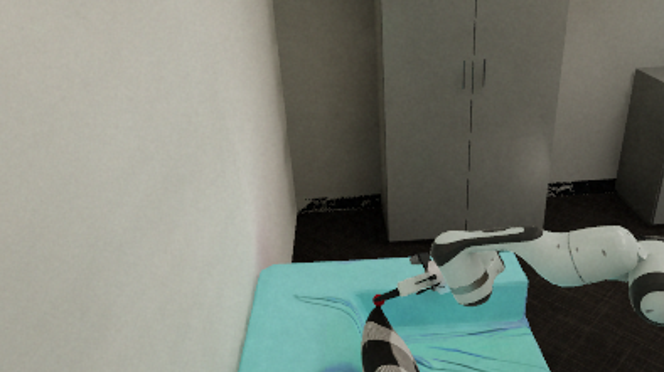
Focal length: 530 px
> Tell me the distance from the viewpoint to the spot at (462,61). Report lengths in feet. Leave out the unit.
8.5
> The spot at (371,357) — depth in feet? Leave out the unit.
4.2
> Please estimate how far the spot at (530,214) lies from the spot at (462,61). Report lengths in feet. Leave out the unit.
3.3
> Using depth, how far is the spot at (371,357) from the spot at (395,137) in feet? Leave out the unit.
5.4
